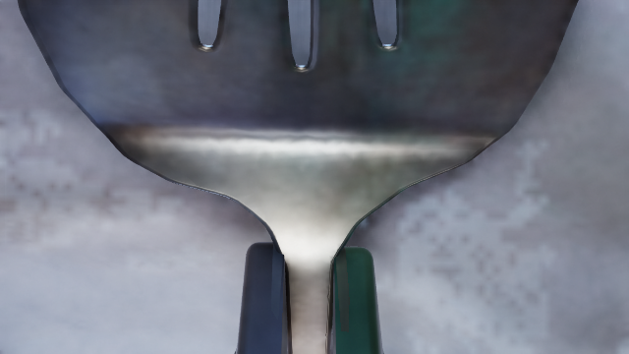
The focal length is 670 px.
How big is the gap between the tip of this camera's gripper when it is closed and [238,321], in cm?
4.5

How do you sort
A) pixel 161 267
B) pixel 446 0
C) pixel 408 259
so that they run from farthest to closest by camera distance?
pixel 161 267 > pixel 408 259 > pixel 446 0

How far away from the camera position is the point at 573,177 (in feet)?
0.334

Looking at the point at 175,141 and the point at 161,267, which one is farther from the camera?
the point at 161,267

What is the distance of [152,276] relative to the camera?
0.151 meters

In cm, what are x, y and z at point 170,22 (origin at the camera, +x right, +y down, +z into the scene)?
(-1.6, -1.7, 7.5)

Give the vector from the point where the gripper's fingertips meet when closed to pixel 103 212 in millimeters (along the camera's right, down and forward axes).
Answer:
(-41, -12, 13)

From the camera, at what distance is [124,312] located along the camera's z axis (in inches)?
6.24

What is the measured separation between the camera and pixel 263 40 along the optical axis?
0.078 meters

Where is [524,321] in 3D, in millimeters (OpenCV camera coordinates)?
(39, 26, 123)

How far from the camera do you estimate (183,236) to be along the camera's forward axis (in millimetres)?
138

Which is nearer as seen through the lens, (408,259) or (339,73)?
(339,73)

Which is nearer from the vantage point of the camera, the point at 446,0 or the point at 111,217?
the point at 446,0

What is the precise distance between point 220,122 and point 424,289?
0.186 feet

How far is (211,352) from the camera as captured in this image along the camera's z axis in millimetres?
169

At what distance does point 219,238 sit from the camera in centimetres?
13.8

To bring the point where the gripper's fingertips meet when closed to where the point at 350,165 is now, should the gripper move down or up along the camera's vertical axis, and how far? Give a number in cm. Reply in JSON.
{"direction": "up", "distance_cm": 2.1}

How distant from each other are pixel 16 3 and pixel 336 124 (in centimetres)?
5.2

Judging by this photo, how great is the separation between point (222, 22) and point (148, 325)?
0.107 metres

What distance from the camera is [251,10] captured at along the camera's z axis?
0.239ft

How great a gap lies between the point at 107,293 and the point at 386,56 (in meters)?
0.101

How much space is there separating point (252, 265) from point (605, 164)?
0.056 m

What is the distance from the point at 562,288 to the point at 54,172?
3.67 inches

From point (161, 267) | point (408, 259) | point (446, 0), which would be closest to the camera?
point (446, 0)

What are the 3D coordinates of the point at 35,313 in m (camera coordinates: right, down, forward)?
(-0.065, 0.032, 0.156)

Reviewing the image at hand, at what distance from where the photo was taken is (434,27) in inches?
2.96

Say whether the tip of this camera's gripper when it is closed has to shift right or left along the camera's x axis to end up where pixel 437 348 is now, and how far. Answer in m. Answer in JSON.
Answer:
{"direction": "right", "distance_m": 0.027}
